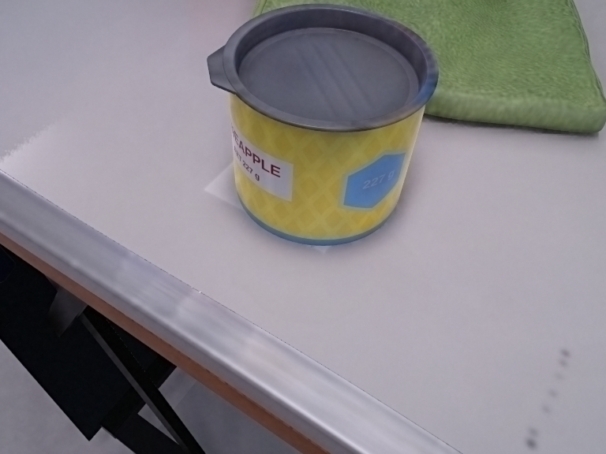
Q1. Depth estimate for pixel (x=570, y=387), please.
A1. 0.158 meters

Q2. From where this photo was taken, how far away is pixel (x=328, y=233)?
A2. 0.181 meters

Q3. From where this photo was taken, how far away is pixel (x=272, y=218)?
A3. 0.182 meters

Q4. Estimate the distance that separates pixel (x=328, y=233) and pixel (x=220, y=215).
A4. 0.042 meters

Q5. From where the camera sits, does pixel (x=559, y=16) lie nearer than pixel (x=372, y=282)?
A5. nope

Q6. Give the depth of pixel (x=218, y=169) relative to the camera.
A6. 0.209 meters

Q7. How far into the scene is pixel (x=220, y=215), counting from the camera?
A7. 0.193 meters

